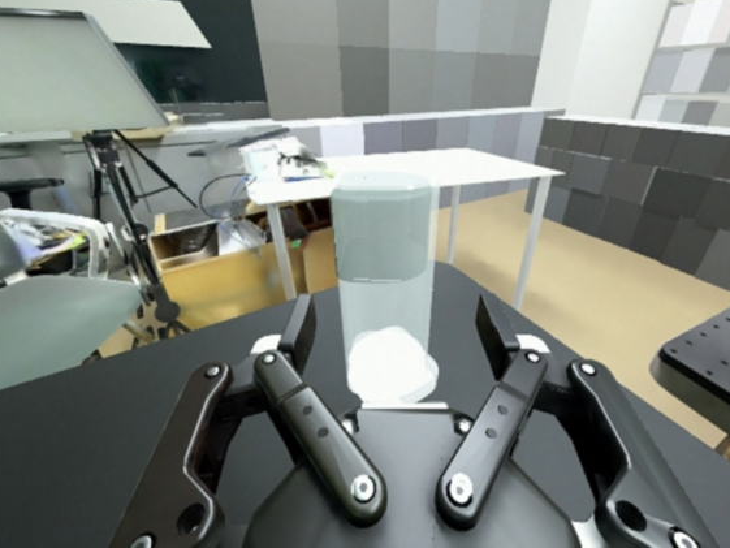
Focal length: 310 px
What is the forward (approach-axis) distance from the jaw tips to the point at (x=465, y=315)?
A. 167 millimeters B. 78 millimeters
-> A.
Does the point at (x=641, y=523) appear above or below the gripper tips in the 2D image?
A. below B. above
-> A.
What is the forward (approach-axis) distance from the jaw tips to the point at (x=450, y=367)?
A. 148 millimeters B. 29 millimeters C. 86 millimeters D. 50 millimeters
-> C.
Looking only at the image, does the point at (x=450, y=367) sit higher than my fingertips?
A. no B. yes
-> A.
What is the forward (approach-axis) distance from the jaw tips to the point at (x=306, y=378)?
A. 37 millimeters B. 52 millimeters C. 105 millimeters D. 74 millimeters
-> D.
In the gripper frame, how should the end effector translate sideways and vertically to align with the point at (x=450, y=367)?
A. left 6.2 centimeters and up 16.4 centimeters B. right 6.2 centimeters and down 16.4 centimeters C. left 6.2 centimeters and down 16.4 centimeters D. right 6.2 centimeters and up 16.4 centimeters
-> B.
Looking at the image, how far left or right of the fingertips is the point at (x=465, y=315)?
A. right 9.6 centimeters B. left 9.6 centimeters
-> A.
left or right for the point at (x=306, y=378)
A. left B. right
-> A.
